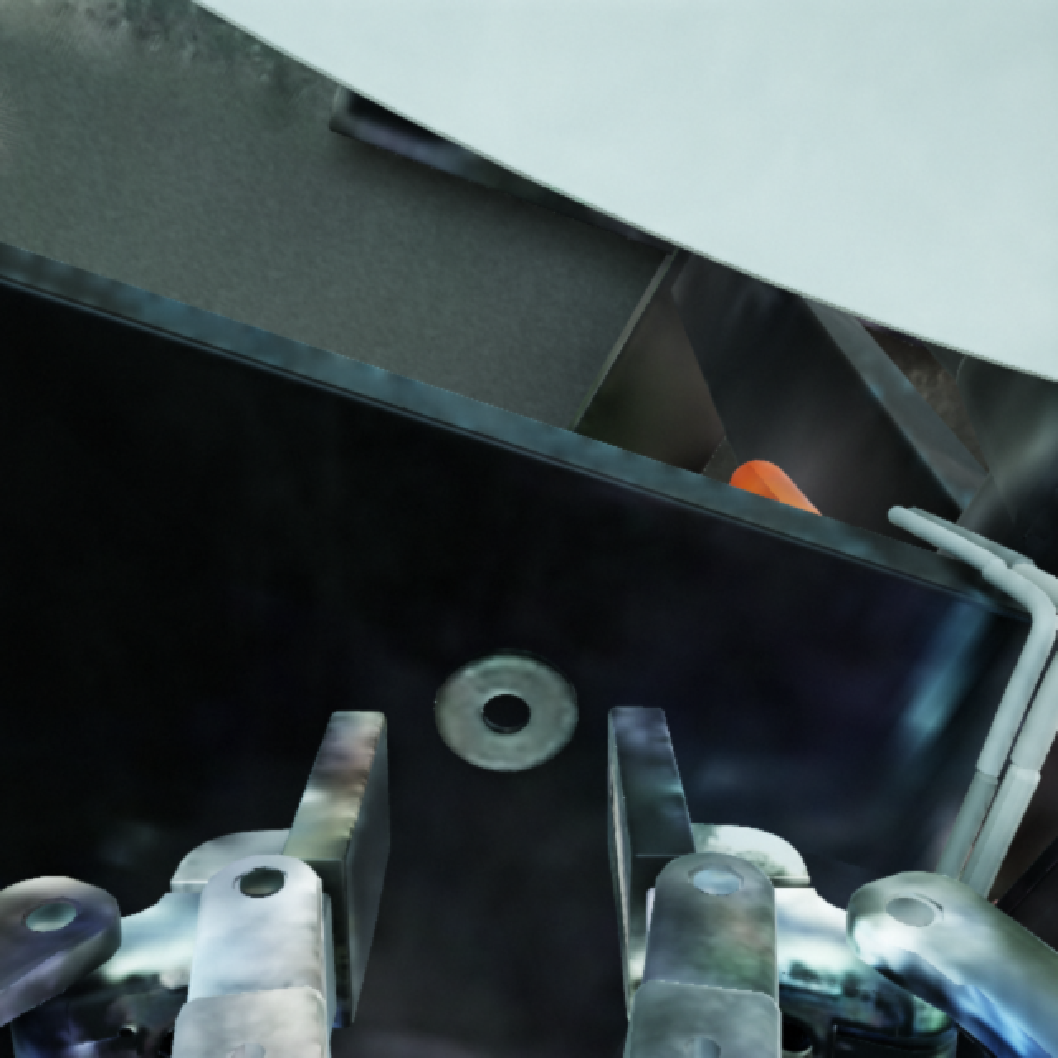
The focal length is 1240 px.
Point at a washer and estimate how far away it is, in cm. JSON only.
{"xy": [552, 711], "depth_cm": 17.8}
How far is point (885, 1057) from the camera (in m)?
0.118
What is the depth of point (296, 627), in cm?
17.4
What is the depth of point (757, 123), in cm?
14.7
